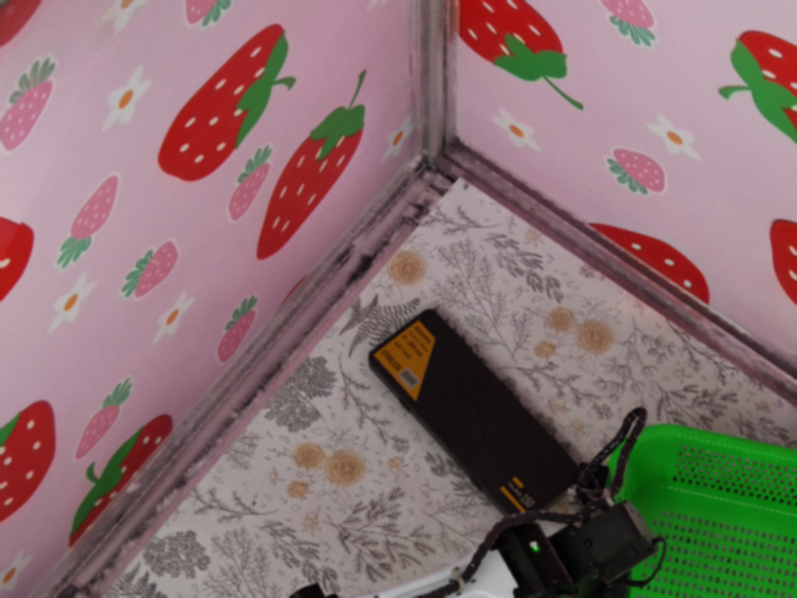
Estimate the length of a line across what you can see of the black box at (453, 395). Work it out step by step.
Real size ≈ 25.4 cm
Opposite edges: (395, 332), (554, 504)
Size in the image = √((554 − 395)² + (504 − 332)²) = 234 px
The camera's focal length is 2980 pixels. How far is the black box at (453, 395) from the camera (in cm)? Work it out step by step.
Depth = focal length × real size ÷ size in the image = 2980 × 25.4 ÷ 234 = 323.5 cm
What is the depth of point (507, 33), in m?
3.032
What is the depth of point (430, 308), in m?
3.203
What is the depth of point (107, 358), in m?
2.894
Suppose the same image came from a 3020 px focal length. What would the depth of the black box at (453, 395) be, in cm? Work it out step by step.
Depth = focal length × real size ÷ size in the image = 3020 × 25.4 ÷ 234 = 327.8 cm
